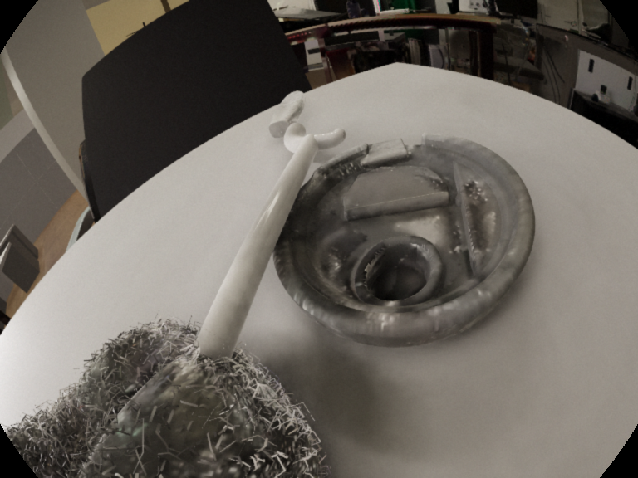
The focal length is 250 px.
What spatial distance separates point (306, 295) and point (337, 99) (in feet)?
0.664

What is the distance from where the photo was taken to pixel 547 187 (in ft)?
0.286

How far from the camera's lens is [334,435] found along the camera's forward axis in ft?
0.176

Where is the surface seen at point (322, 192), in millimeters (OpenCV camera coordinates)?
(2, -18, 101)

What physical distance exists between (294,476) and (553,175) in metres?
0.161

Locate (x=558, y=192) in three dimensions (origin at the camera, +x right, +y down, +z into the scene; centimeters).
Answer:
(11.6, -2.2, 8.3)

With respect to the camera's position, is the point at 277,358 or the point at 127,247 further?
the point at 127,247

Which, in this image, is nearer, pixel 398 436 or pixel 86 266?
pixel 398 436

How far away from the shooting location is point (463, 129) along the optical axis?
0.132m

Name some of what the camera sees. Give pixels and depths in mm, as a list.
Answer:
- grey lid (375, 231): 82 mm

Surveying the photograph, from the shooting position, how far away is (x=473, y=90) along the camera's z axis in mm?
175

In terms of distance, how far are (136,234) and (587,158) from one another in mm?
306

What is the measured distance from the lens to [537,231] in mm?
75

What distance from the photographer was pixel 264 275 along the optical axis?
0.312 ft

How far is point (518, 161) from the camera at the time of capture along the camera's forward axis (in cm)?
10.3

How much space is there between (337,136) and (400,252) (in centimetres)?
7.1

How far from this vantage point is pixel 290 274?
7.0cm

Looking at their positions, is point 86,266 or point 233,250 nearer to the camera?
point 233,250
